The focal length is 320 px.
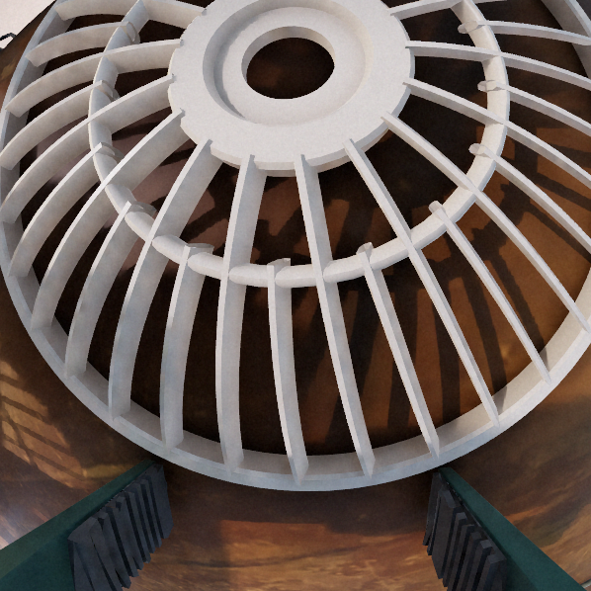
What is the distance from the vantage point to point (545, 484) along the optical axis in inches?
3.01

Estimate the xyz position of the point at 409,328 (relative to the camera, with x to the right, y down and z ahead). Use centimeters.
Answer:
(2.6, 0.7, 7.1)

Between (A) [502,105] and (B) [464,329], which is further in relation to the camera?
(B) [464,329]

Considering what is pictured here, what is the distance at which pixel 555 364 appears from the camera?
60 mm

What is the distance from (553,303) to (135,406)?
0.12 meters

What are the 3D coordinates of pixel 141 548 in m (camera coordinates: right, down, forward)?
(-0.044, 0.066, 0.061)

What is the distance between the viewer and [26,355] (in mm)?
83

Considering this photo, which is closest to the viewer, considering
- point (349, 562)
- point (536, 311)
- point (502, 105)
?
point (502, 105)

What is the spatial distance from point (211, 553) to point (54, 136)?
0.15 meters

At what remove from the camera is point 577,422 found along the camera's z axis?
7.1cm

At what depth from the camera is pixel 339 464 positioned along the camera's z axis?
0.240 feet

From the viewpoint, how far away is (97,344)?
7.9 cm

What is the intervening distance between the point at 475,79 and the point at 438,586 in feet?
0.62

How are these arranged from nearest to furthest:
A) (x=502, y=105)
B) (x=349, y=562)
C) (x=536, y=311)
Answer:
(x=502, y=105), (x=536, y=311), (x=349, y=562)

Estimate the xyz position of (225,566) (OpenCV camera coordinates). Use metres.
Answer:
(-0.031, 0.108, 0.095)

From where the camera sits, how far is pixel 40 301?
6.3 cm

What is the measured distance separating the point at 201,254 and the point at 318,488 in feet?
0.20

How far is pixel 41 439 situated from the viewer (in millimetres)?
91

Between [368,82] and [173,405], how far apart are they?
73 mm

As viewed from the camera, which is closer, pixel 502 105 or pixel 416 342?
pixel 502 105

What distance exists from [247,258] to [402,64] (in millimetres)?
42

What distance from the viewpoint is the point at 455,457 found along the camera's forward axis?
66 millimetres
